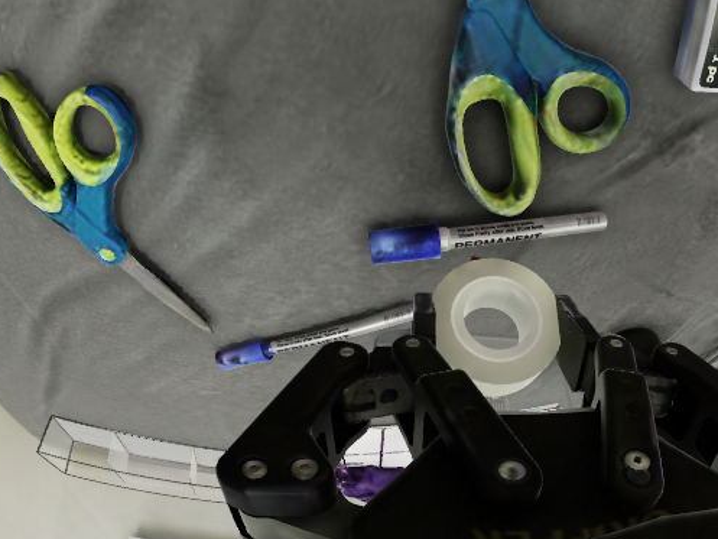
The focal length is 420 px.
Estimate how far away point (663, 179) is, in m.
0.215
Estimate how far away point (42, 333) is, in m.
0.257
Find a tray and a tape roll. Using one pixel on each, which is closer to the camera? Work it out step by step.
Tray: pixel (197, 476), depth ≈ 43.8 cm
Tape roll: pixel (504, 374), depth ≈ 14.6 cm
Depths: 14.6 < 43.8
Answer: tape roll
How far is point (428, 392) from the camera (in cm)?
9.3
